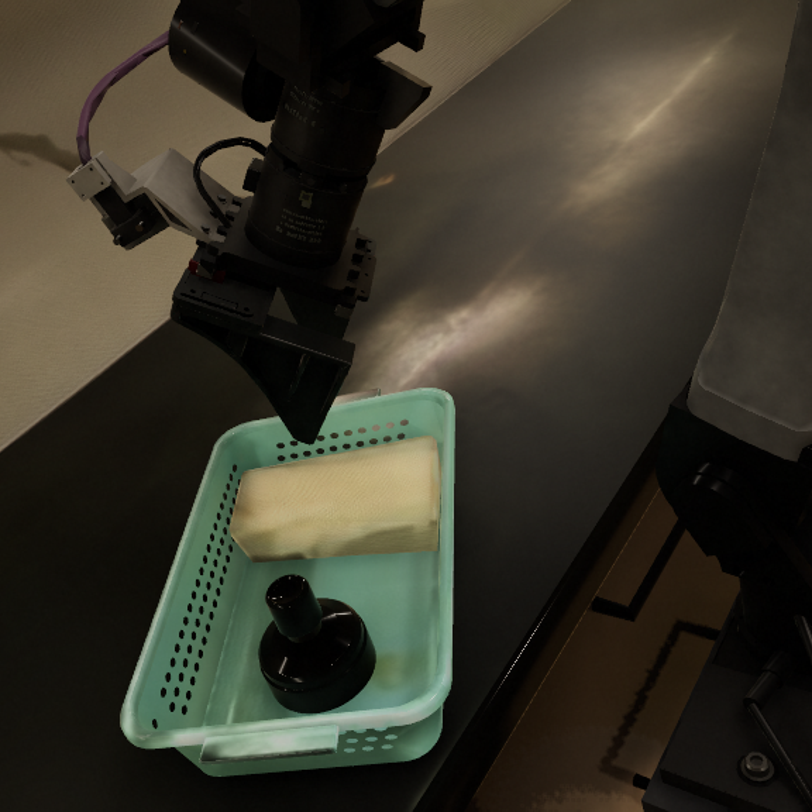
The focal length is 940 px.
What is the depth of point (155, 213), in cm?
52.9
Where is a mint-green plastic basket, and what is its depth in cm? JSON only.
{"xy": [416, 615], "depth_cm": 56.4}
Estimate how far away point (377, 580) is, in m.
0.600
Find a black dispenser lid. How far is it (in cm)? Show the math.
Pixel: (319, 643)
Edge pixels: (309, 713), (324, 598)
Size in the image = sqrt((324 - 309)^2 + (713 - 598)^2) = 116 px
Real size: about 6.6 cm
Distance from the camera = focal length * real size / size in the image = 940 * 6.6 / 116 = 53.5 cm
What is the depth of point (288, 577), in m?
0.529
